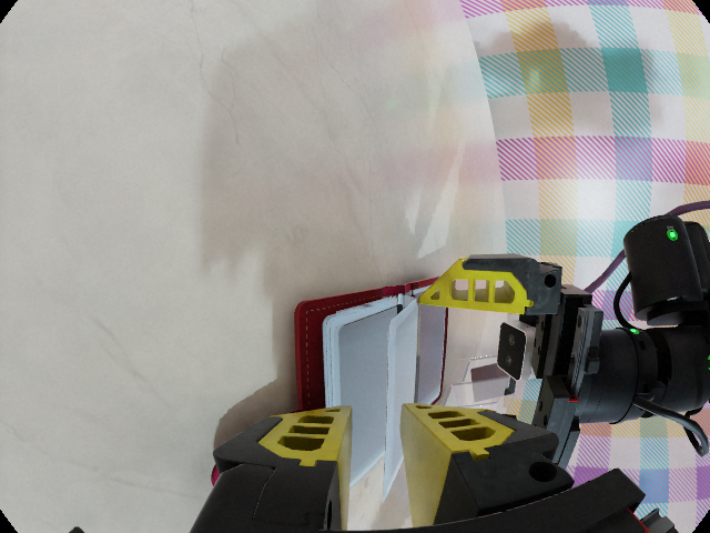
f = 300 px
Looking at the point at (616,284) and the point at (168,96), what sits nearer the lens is the point at (168,96).
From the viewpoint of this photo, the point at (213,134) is 7.6 cm away.
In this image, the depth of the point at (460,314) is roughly 29.0 cm.
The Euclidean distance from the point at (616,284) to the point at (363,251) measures 70.0 cm.
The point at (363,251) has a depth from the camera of 14.1 cm.
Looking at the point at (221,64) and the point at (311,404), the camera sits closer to the point at (221,64).
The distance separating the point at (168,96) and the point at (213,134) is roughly 1.9 cm.
